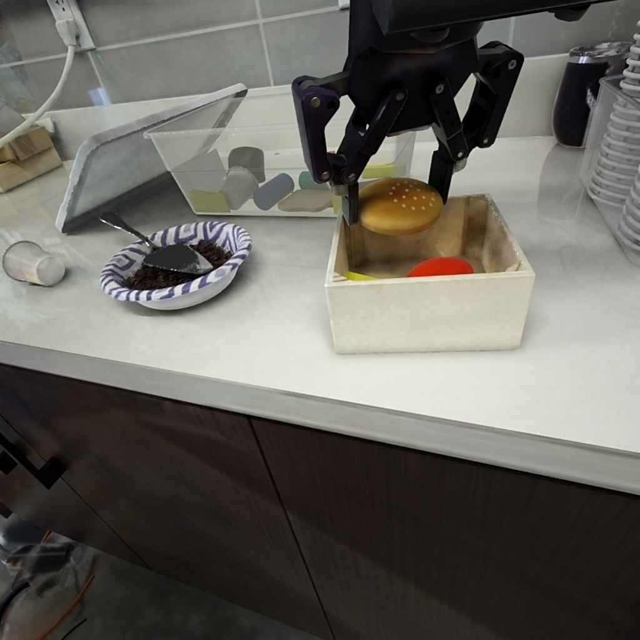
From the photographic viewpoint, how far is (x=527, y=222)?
0.428 metres

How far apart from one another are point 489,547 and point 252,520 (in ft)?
0.934

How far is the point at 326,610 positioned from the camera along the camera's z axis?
645mm

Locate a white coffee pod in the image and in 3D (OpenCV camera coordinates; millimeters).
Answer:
[39, 260], at (-311, -65, 444)

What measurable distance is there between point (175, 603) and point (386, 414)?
1.015 m

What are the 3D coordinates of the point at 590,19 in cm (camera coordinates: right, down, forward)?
(37.4, -41.5, 55.3)

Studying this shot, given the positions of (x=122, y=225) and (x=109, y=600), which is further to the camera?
(x=109, y=600)

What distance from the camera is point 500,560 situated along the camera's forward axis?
0.361 meters

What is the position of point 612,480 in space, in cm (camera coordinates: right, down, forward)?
(16.9, 9.3, 23.2)

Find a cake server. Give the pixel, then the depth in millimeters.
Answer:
[178, 254], 410 millimeters

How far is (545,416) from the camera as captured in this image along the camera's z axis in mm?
238

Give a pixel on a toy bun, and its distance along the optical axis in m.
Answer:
[409, 195], 0.300 m

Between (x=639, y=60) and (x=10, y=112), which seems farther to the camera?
(x=10, y=112)

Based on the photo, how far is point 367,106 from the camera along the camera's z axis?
24.1 cm

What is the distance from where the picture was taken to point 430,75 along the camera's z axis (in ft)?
0.777

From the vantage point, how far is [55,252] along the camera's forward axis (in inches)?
21.52

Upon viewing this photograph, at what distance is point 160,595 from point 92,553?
252mm

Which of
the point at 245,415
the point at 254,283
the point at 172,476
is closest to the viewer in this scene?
the point at 245,415

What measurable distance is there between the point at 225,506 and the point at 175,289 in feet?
1.011

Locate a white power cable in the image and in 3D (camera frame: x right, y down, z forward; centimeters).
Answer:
(66, 27), at (-49.3, -56.8, 77.8)

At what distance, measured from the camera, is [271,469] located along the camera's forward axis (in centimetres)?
39.9
